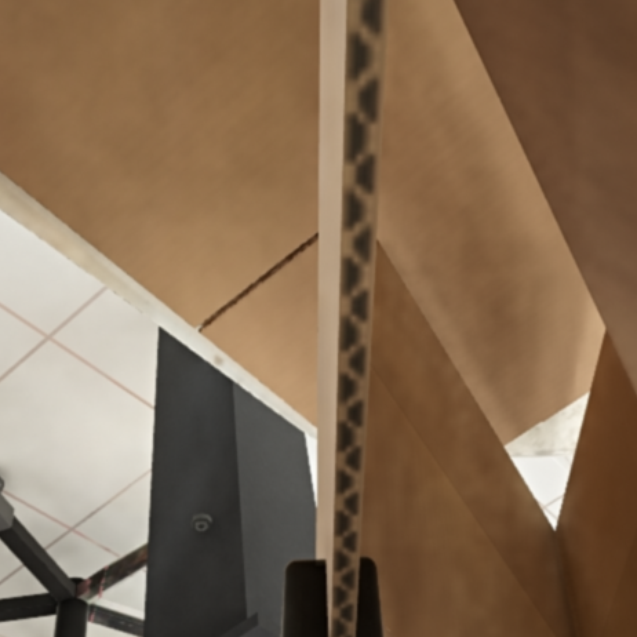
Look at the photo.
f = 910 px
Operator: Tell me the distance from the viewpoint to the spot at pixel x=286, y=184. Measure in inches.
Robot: About 19.4 inches from the camera.
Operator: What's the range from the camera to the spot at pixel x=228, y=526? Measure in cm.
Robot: 90.8 centimetres.
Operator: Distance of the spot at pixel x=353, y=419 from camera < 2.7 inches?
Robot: no
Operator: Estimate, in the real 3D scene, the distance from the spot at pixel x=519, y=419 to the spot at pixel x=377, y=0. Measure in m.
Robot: Approximately 0.574 metres.
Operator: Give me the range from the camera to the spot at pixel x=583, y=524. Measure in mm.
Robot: The depth is 577 millimetres.
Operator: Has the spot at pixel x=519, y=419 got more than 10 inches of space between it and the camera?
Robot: yes
